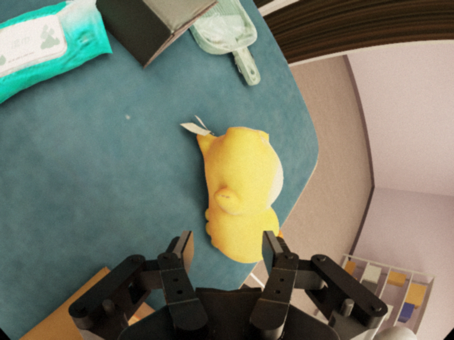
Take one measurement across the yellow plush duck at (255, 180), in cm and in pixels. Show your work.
Actual size: about 10.1 cm
Edge pixels: (208, 192), (283, 174)
Apparent size = sqrt((283 - 208)^2 + (192 - 174)^2) = 77 px
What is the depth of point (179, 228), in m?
0.30
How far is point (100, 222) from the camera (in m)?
0.23
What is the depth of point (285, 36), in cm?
103.4
